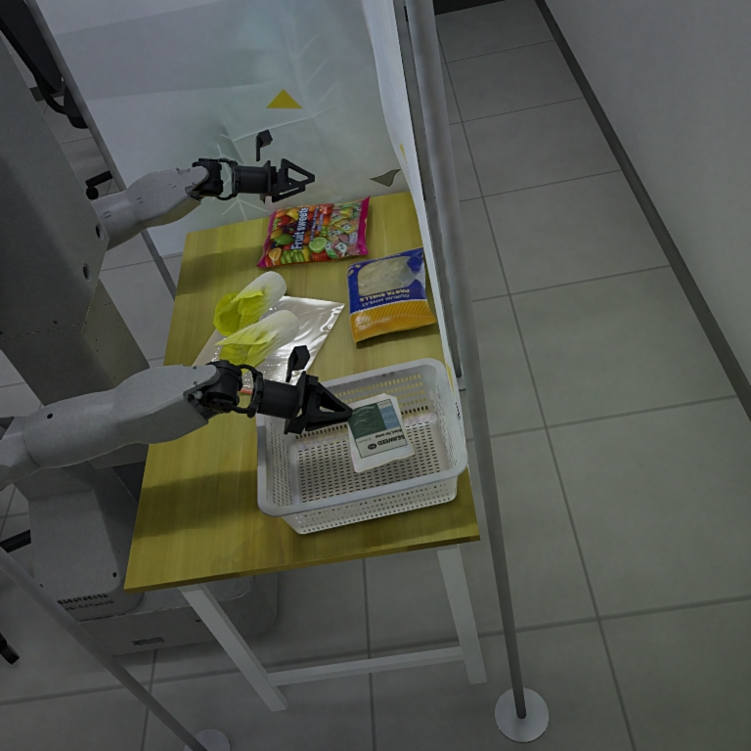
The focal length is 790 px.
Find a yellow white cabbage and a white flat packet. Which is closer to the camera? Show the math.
Yellow white cabbage: at (243, 312), depth ≈ 163.8 cm
White flat packet: at (385, 436), depth ≈ 128.3 cm
Depths: 128.3 < 163.8
Closer to the camera: white flat packet
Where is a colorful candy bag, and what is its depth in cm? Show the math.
Position in the image: (345, 238)
Edges: (265, 240), (366, 226)
Size in pixels = √((366 - 265)² + (240 - 226)²) = 102 px
Real size ≈ 24.6 cm
Distance from the camera = focal length × real size / size in pixels = 790 × 24.6 / 102 = 190.5 cm
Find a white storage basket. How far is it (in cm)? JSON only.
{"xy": [437, 419], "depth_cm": 143.0}
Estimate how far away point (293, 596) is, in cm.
209.0
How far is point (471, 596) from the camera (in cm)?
199.4
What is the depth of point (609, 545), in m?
2.02
